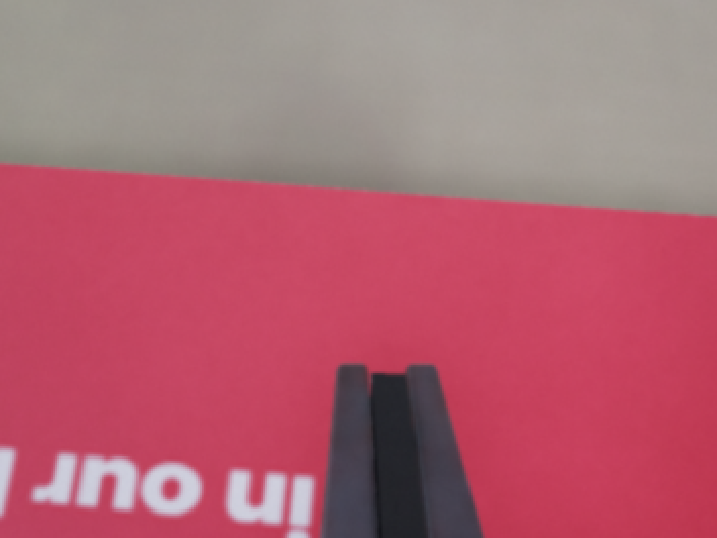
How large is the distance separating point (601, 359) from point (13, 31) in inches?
5.46

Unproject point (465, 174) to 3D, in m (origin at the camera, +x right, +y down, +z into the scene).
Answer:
(0.021, -0.019, 0.233)

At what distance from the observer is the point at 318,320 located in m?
0.20

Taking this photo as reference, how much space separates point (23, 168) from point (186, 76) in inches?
1.65

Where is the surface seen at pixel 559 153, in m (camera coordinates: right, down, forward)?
(0.040, -0.023, 0.236)

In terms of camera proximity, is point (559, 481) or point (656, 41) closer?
point (559, 481)

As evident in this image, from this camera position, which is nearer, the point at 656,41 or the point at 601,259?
the point at 601,259

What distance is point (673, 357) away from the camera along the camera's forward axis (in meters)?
0.20

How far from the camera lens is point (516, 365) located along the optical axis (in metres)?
0.20

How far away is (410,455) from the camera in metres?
0.14

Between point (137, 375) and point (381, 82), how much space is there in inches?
3.25

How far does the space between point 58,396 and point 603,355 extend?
0.09 meters

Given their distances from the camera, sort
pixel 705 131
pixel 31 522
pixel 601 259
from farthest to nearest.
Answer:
1. pixel 705 131
2. pixel 601 259
3. pixel 31 522

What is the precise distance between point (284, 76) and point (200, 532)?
0.10 meters

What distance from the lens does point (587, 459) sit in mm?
195

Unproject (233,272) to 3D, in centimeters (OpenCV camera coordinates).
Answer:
(-2.2, 0.1, 20.9)

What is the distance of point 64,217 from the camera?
0.21m

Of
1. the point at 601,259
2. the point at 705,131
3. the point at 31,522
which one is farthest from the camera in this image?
the point at 705,131

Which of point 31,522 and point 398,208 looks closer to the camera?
point 31,522

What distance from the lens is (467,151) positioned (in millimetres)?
236

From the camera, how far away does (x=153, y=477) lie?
0.630 feet

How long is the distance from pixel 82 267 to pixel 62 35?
6.3 cm

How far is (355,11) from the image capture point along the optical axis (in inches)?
9.87
